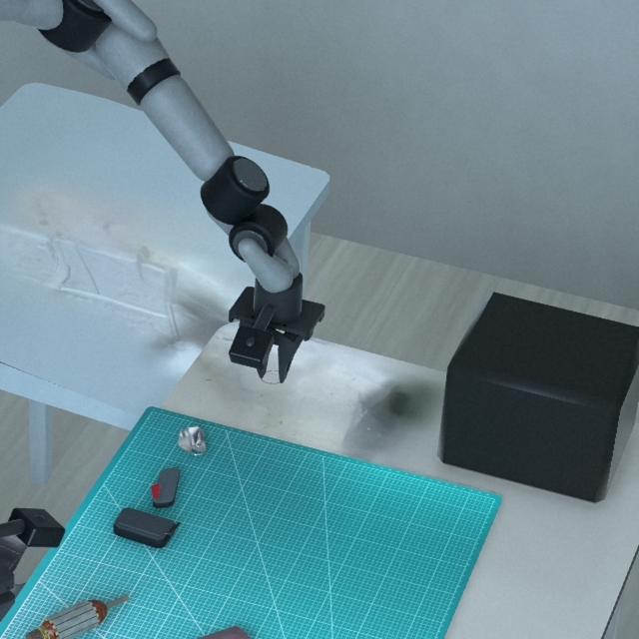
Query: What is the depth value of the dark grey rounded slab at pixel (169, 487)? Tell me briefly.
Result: Estimated at 2.59m.
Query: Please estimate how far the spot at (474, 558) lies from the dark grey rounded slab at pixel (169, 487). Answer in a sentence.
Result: The distance is about 0.36m.
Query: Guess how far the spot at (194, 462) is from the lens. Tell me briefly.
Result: Roughly 2.65m.
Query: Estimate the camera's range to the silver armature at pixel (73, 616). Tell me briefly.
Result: 2.37m, roughly.
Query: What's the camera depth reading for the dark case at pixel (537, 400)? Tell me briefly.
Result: Roughly 2.58m.
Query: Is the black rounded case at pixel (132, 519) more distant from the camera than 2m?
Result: yes
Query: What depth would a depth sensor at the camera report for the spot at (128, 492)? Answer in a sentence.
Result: It's 2.60m away.
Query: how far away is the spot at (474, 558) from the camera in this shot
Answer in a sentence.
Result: It's about 2.54m away.
